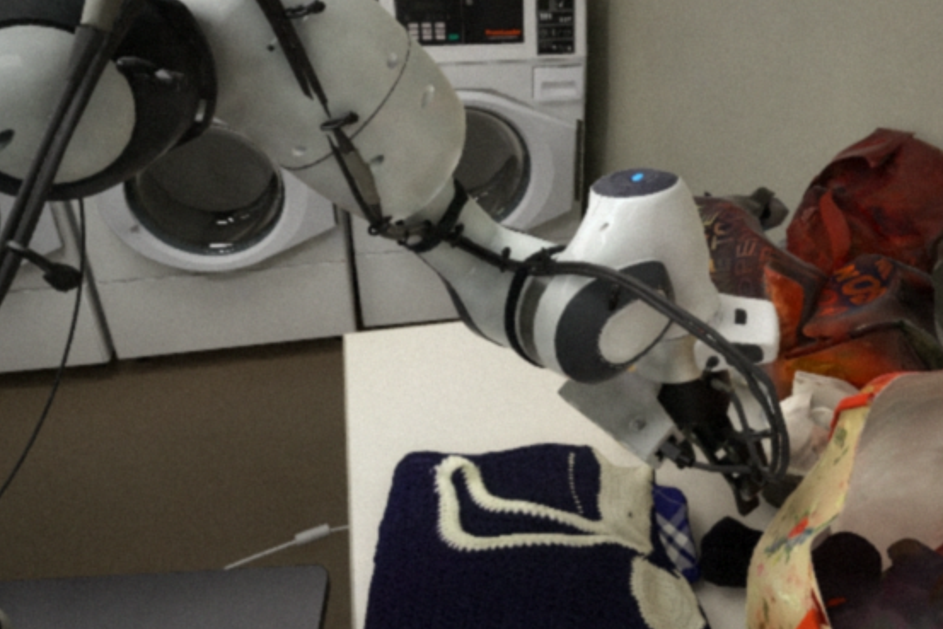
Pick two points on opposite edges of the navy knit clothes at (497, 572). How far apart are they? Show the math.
Physical span ≈ 29.4 cm
Edge pixels: (373, 572), (682, 572)
Apparent span = 682 - 373 = 309 px
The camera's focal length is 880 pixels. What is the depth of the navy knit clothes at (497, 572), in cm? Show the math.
Distance from the camera = focal length × physical span / apparent span = 880 × 29.4 / 309 = 83.7 cm
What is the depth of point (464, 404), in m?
1.128
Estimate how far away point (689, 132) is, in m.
1.962
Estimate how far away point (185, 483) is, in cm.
226.1
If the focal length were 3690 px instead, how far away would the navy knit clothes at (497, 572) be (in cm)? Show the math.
Distance from the camera = focal length × physical span / apparent span = 3690 × 29.4 / 309 = 351.1 cm
